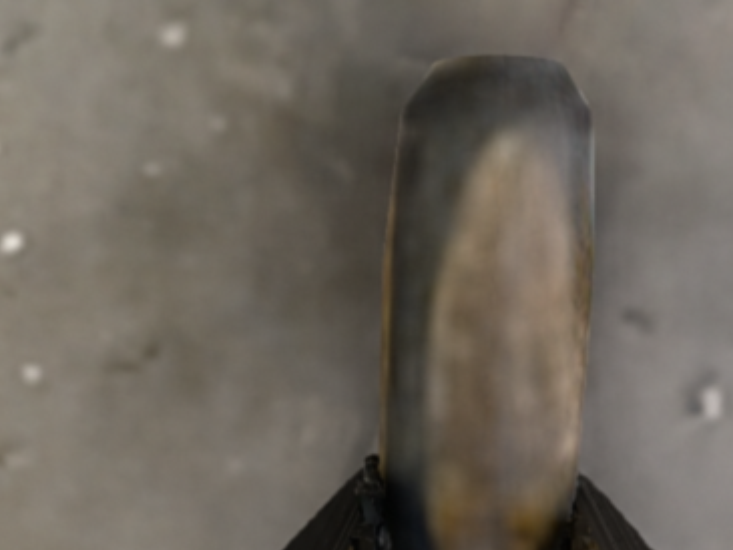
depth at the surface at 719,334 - 11.1 cm
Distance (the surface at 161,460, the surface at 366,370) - 3.8 cm
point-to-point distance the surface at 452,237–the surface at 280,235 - 4.9 cm
